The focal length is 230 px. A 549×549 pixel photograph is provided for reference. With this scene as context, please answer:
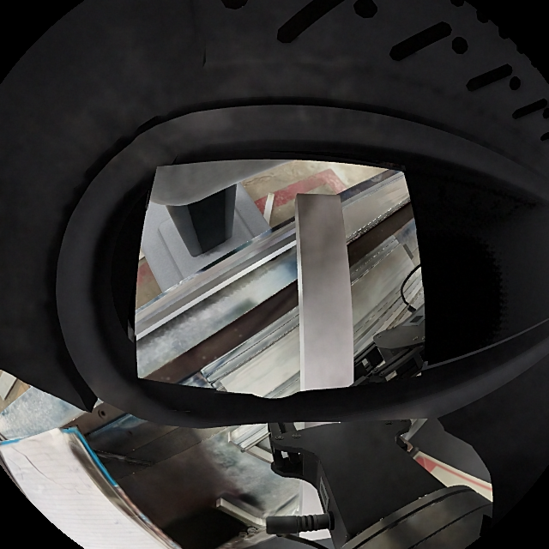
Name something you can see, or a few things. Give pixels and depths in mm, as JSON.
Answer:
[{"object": "bar", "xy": [325, 244], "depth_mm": 178}]

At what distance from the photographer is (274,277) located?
0.337m

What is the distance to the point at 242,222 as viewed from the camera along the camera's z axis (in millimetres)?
829

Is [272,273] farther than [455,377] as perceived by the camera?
Yes

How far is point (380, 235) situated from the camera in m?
0.360

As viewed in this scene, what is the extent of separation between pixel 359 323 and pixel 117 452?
44.2 cm

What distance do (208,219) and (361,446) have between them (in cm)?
56.0

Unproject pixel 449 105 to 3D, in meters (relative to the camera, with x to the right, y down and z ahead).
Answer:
(0.017, -0.016, 0.013)

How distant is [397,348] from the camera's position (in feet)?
0.521

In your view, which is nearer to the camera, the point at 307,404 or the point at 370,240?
the point at 307,404

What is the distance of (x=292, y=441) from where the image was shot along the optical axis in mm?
105

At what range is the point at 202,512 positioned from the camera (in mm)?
226

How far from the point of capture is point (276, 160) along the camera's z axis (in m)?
0.132

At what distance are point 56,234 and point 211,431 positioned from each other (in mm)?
354

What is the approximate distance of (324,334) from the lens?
0.536 ft

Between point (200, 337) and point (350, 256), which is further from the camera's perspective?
point (350, 256)

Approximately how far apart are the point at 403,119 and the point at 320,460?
0.124m

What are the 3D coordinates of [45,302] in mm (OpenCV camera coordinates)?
(-18, 2, 11)
